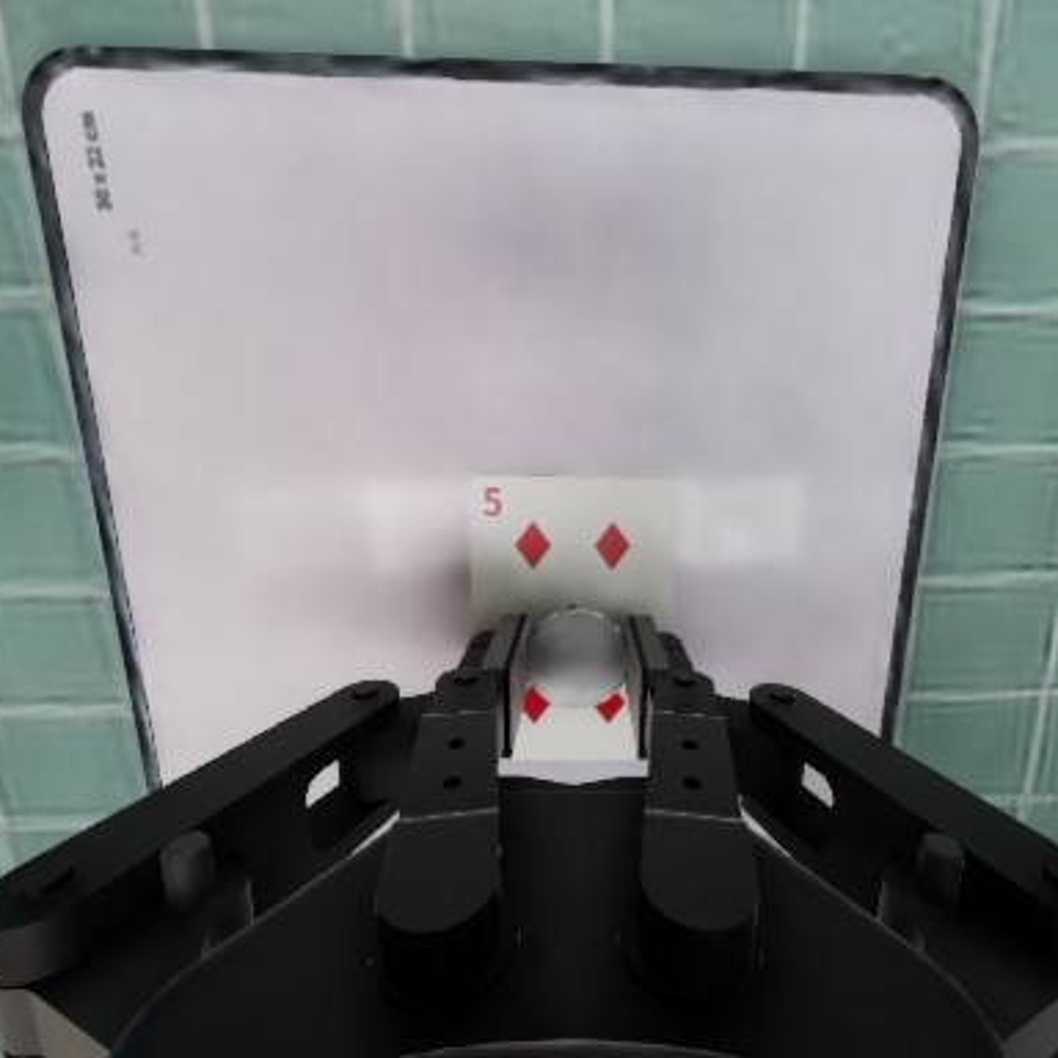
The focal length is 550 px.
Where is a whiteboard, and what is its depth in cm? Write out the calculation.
Location: (681, 230)
Endpoints: (77, 417), (936, 447)
Apparent size = sqrt((936 - 77)**2 + (447 - 417)**2) = 860 px
Physical size ~ 22.9 cm
Distance from the camera = focal length * physical size / apparent size = 550 * 22.9 / 860 = 14.6 cm
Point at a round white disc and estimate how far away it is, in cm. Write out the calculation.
Location: (579, 637)
Endpoints: (526, 658), (628, 658)
Apparent size = 628 - 526 = 102 px
Physical size ~ 2.8 cm
Distance from the camera = focal length * physical size / apparent size = 550 * 2.8 / 102 = 15.1 cm
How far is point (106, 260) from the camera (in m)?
0.135
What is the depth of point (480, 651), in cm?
13.7
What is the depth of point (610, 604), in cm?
15.8
